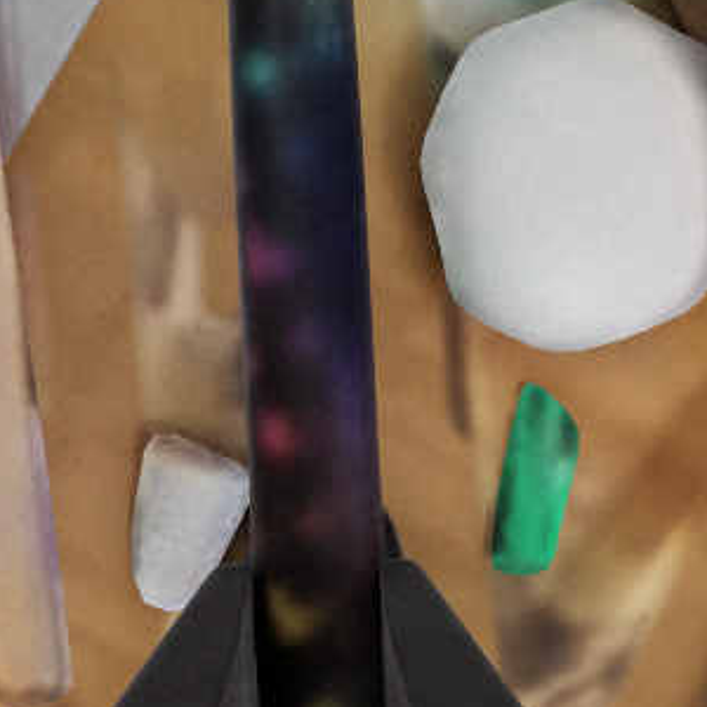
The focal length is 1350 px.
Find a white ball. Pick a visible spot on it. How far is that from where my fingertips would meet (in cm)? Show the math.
Where the fingertips would meet: pixel (317, 616), depth ≈ 11.8 cm
White ball: pixel (604, 222), depth ≈ 20.5 cm
Forward = object depth - fingertip depth = 20.5 - 11.8 = 8.7 cm
Right of the fingertips ≈ 4.5 cm
Down from the fingertips ≈ -4.2 cm
Straight-line distance = √(forward² + right² + down²) = √(8.7² + 4.5² + (-4.2)²) = 10.7 cm
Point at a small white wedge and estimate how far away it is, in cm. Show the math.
Pixel: (173, 531)
Opposite edges: (141, 594), (209, 450)
Apparent span = √((209 - 141)² + (594 - 450)²) = 159 px
Physical span ≈ 2.3 cm
Distance = focal length · physical span / apparent span = 1350 · 2.3 / 159 = 19.5 cm
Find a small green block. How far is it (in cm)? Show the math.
Pixel: (538, 472)
Opposite edges: (513, 574), (555, 398)
Apparent span = √((555 - 513)² + (574 - 398)²) = 181 px
Physical span ≈ 2.9 cm
Distance = focal length · physical span / apparent span = 1350 · 2.9 / 181 = 21.6 cm
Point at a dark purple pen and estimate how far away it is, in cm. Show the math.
Pixel: (302, 50)
Opposite edges: (238, 244), (367, 238)
Apparent span = √((367 - 238)² + (244 - 238)²) = 129 px
Physical span ≈ 1.1 cm
Distance = focal length · physical span / apparent span = 1350 · 1.1 / 129 = 11.5 cm
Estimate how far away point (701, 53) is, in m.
0.215
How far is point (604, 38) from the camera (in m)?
0.208
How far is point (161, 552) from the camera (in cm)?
19.8
